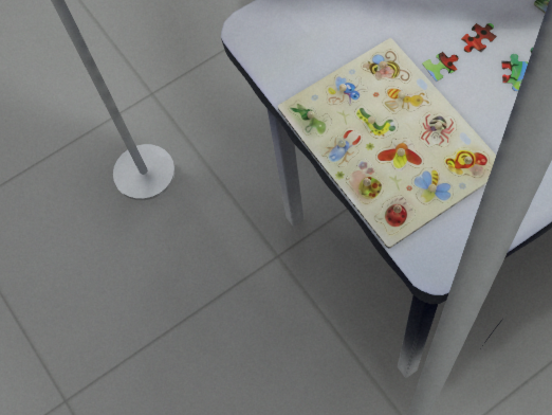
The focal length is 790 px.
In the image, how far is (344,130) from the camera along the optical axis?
1.230m

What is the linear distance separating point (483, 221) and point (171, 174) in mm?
1739

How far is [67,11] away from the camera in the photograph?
1.512 m

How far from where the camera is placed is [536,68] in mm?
264

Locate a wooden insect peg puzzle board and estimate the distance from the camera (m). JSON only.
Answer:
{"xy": [409, 122], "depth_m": 1.226}

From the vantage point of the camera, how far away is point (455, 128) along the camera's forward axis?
1.214 metres

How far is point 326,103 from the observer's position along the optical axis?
4.114ft

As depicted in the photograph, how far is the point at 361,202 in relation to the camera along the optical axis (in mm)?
1174

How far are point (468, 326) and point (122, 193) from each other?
1641 millimetres

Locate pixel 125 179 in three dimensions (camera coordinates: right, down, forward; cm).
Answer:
(-38.9, -7.2, 207.4)

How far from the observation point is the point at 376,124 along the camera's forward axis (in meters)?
1.229

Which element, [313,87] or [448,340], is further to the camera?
[313,87]

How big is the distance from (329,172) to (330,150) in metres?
0.037

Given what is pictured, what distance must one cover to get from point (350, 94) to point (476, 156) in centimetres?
22.2

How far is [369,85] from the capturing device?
126.2 centimetres

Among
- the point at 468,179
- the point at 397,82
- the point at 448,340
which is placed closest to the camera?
the point at 448,340

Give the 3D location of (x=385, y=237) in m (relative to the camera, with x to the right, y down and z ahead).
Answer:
(0.160, 0.044, 1.146)

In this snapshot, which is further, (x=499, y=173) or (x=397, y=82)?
(x=397, y=82)
